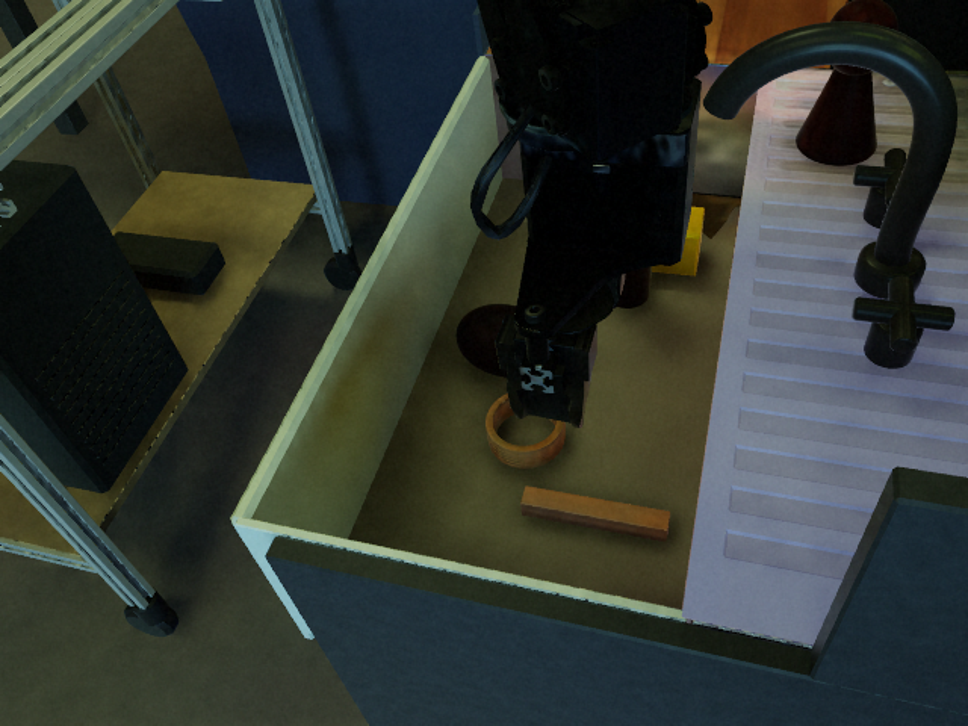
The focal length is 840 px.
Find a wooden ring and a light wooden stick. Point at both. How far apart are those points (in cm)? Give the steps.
Wooden ring: at (516, 460), depth ≈ 41.8 cm
Light wooden stick: at (586, 515), depth ≈ 39.0 cm
Offset in the image plane ≈ 3.8 cm
Depth offset = 41.8 - 39.0 = 2.8 cm
Total distance = √(offset in the image plane² + depth offset²) = √(3.8² + 2.8²) = 4.7 cm
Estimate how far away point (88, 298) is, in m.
0.72
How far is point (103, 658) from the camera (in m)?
0.86
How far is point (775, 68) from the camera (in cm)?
29.5
